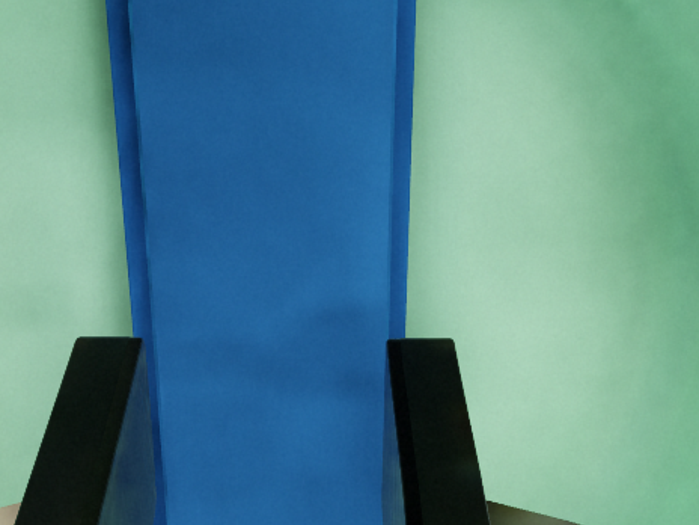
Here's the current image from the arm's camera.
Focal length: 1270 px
Looking through the camera, point (x=76, y=58) is about 0.140 metres away.
Between point (x=464, y=373) and point (x=187, y=294), the nearer to the camera turns out to be point (x=187, y=294).
In camera coordinates, point (x=173, y=441) has a depth of 0.148 metres.
From where the picture was taken, point (x=637, y=39) is about 0.141 metres away.
